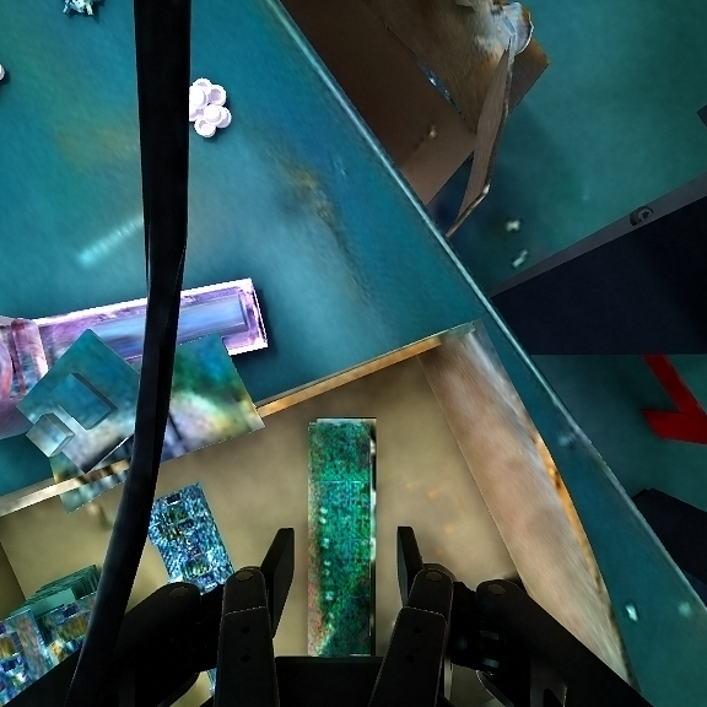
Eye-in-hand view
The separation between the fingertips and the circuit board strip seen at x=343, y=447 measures 4.3 centimetres.
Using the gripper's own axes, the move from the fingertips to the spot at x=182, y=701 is 8.4 centimetres to the left, 9.0 centimetres down and 2.2 centimetres forward.
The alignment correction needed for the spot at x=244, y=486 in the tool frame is 5.2 centimetres to the left and 1.9 centimetres up.
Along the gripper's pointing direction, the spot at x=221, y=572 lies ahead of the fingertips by 2.1 centimetres.
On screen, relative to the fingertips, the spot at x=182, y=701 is lower.
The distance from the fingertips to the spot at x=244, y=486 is 6.0 centimetres.
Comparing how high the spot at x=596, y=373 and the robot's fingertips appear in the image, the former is higher.
